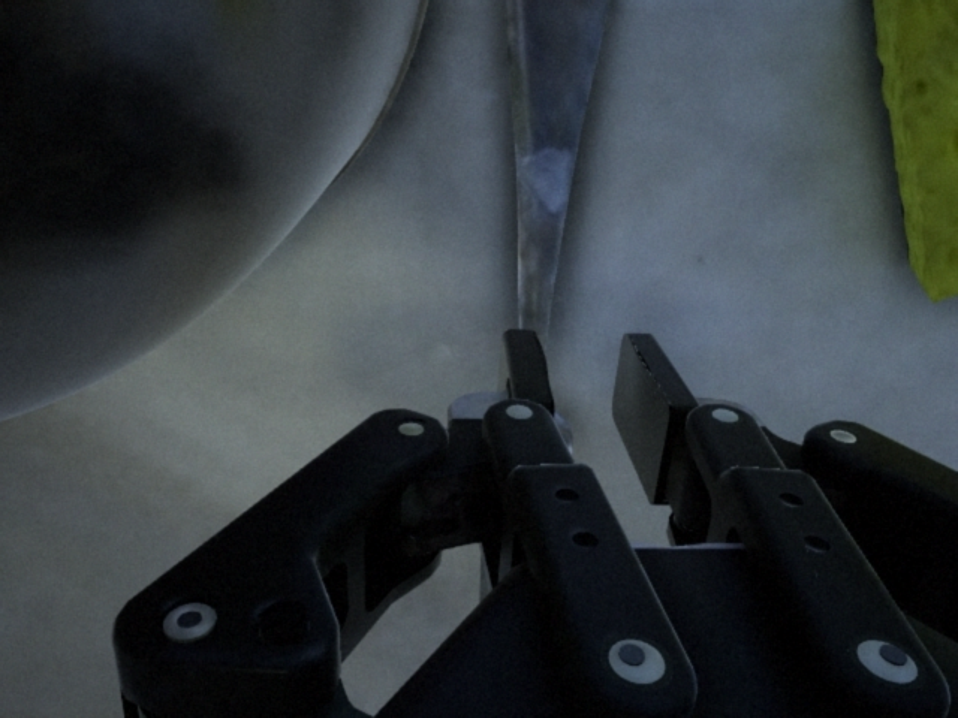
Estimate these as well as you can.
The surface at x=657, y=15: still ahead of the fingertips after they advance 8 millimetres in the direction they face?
yes
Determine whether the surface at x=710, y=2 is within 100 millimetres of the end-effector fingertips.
yes
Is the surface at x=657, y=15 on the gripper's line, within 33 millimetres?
no
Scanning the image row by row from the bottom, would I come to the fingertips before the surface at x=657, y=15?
yes
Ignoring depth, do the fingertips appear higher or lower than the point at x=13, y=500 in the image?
higher
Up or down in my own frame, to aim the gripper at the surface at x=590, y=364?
down
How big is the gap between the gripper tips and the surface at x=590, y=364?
roughly 40 millimetres
